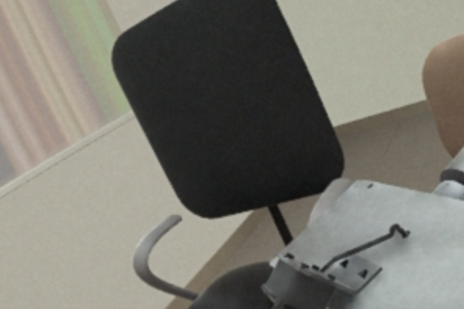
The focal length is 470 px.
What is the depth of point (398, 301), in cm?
18.2
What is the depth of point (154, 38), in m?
1.062
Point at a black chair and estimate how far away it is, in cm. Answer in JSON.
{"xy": [218, 119], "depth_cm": 106.1}
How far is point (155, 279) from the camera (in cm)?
109.8
